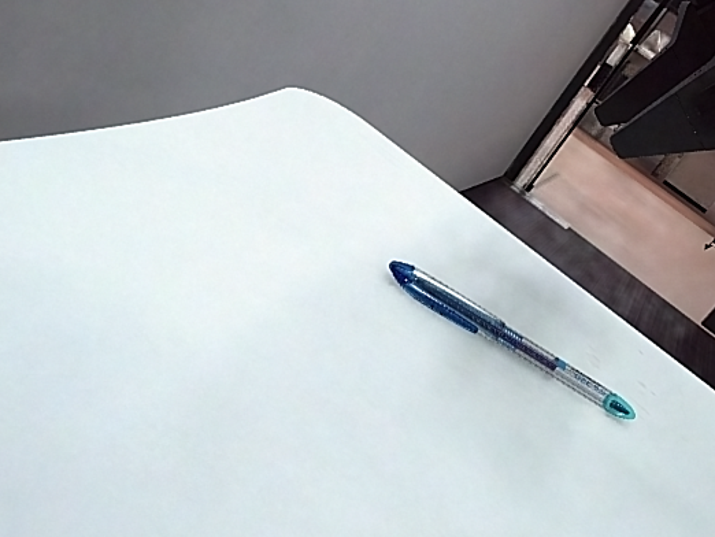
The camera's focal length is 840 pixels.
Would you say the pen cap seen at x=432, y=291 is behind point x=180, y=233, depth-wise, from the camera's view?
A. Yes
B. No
A.
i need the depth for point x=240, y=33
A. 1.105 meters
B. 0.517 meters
A.
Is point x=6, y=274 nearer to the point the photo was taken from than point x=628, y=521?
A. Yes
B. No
A.
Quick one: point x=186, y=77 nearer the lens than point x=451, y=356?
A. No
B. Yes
A.
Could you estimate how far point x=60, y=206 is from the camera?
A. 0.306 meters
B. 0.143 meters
A.
